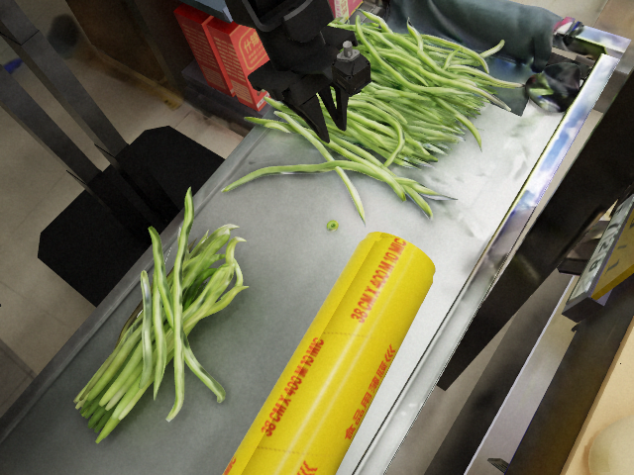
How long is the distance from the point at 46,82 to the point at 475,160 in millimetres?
872

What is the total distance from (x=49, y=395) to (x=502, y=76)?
725mm

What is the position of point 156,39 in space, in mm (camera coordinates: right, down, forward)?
(-593, -731, 1740)

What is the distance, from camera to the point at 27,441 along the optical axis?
528 millimetres

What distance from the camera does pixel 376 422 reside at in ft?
1.642

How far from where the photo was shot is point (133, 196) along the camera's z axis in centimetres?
154.0

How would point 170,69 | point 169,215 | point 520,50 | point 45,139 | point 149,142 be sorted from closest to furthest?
point 520,50
point 45,139
point 169,215
point 149,142
point 170,69

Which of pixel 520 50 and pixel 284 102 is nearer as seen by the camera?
pixel 284 102

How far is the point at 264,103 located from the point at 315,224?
1.285 meters

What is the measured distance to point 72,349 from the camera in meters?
0.572

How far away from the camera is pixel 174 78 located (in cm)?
191.2

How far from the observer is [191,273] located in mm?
522

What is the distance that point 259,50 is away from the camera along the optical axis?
1.630 m

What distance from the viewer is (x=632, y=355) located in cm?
23.5

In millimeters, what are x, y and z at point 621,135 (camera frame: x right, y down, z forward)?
(225, -76, 349)

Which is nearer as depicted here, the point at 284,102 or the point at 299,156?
the point at 284,102

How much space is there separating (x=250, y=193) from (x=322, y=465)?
14.02 inches

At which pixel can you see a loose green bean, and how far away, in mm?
(436, 92), 607 mm
